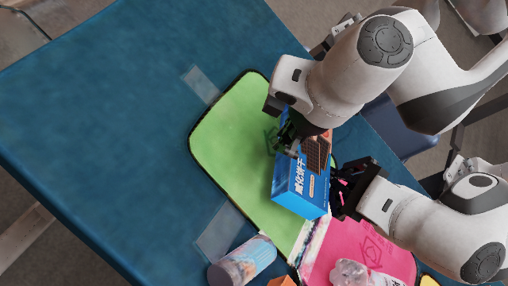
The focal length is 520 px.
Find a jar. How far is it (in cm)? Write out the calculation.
Position in the image: (257, 257)
Opposite edges: (242, 244), (262, 270)
Size in pixels = √((262 − 242)² + (270 − 244)²) = 33 px
Physical size ≈ 5.1 cm
Depth = focal length × physical size / size in pixels = 520 × 5.1 / 33 = 80.4 cm
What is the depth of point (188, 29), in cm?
97.5
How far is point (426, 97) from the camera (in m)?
0.666
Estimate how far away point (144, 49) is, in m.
0.881
